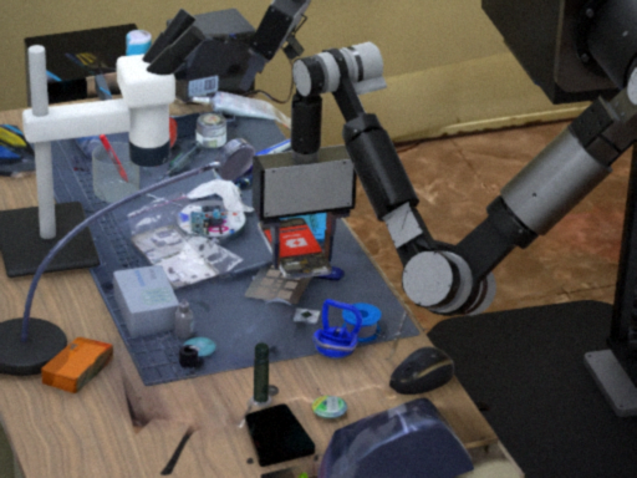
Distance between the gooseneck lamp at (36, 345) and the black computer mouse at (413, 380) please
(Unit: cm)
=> 53 centimetres
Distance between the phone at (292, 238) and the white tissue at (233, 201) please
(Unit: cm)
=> 19 centimetres
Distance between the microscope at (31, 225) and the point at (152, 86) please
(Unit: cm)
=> 32 centimetres
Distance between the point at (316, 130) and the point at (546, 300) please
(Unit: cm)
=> 158 centimetres
